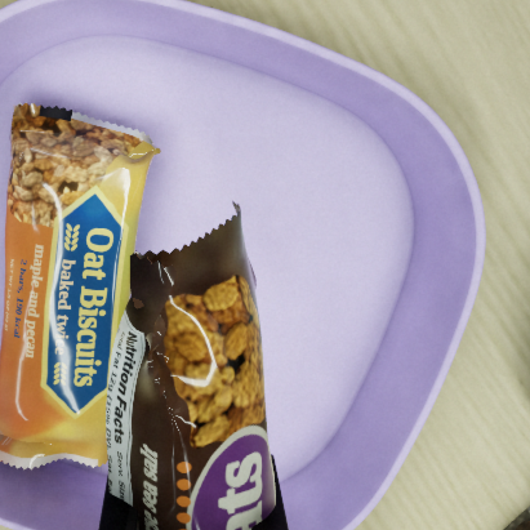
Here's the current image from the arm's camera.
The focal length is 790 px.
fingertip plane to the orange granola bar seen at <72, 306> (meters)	0.077
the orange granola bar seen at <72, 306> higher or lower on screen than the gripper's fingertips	higher
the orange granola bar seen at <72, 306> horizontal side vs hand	left
